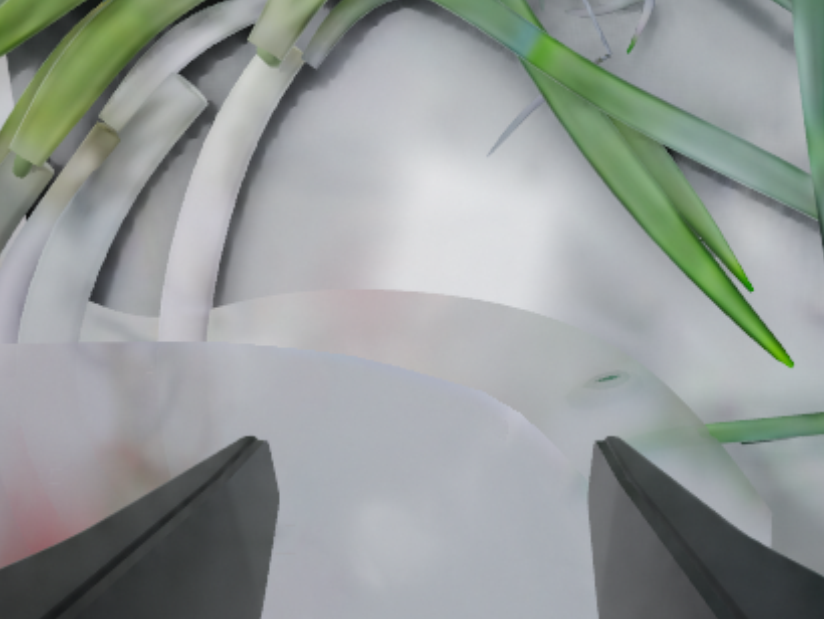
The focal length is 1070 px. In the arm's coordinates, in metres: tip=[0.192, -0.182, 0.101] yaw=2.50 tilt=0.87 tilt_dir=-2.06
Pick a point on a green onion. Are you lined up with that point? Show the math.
Green onion: pixel (720, 153)
Spot straight below the gripper: (550, 405)
Gap right in the image ≈ 0.039 m
Gap up in the image ≈ 0.055 m
Image right, in the arm's axes = (cos(yaw), sin(yaw)) = (cos(2.50), sin(2.50)) = (-0.801, 0.598)
Image up, in the arm's axes = (-sin(yaw), cos(yaw)) = (-0.598, -0.801)
Move = gap right × image right + gap up × image up = 0.039 × (-0.801, 0.598) + 0.055 × (-0.598, -0.801) = (-0.064, -0.021) m
Target = tip + move = (0.192, -0.182) + (-0.064, -0.021) = (0.128, -0.203) m
Length of the move = √((-0.064)² + (-0.021)²) = 0.067 m
Lined up (within 0.02 m)? 0.067 ≥ 0.02, so no
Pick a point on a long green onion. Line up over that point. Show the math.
Long green onion: pixel (260, 99)
Spot straight below the gripper: (550, 405)
Gap right in the image ≈ -0.069 m
Gap up in the image ≈ 0.073 m
Image right, in the arm's axes = (cos(yaw), sin(yaw)) = (cos(2.50), sin(2.50)) = (-0.801, 0.598)
Image up, in the arm's axes = (-sin(yaw), cos(yaw)) = (-0.598, -0.801)
Move = gap right × image right + gap up × image up = -0.069 × (-0.801, 0.598) + 0.073 × (-0.598, -0.801) = (0.012, -0.100) m
Target = tip + move = (0.192, -0.182) + (0.012, -0.100) = (0.204, -0.282) m
Length of the move = √(0.012² + (-0.100)²) = 0.101 m
Already lined up (within 0.02 m)? 0.101 ≥ 0.02, so no
